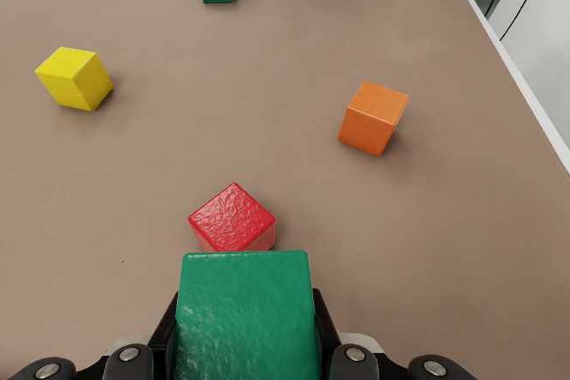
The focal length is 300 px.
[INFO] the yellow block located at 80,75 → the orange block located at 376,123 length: 317 mm
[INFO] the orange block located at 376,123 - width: 49 mm
